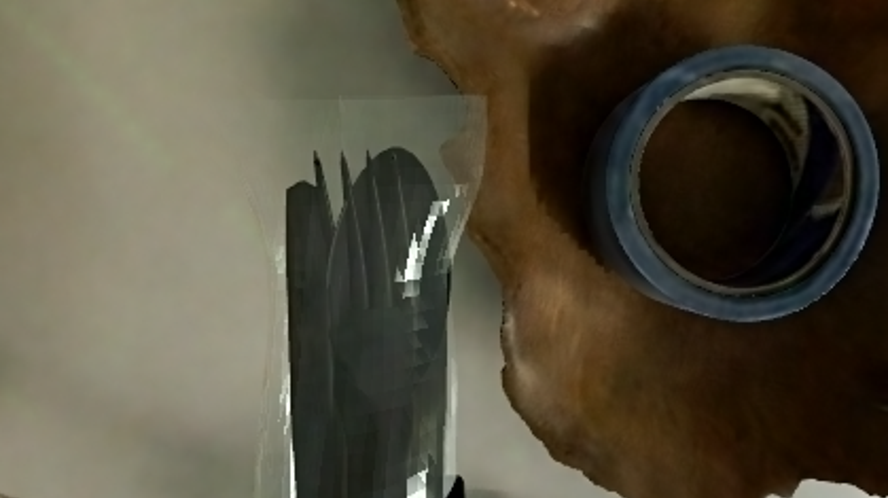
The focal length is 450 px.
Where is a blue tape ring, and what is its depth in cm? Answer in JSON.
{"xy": [836, 227], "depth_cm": 15.8}
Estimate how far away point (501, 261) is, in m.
0.154
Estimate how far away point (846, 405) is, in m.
0.168
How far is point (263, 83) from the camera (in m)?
0.194
